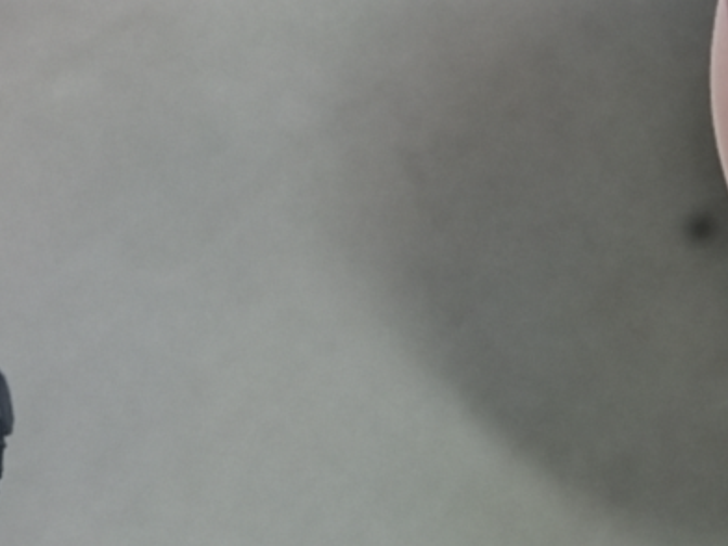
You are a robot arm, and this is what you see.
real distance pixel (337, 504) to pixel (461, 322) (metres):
0.04
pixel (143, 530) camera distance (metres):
0.22
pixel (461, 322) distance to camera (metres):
0.24
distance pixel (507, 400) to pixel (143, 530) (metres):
0.06
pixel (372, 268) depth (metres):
0.25
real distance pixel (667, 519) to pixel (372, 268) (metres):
0.07
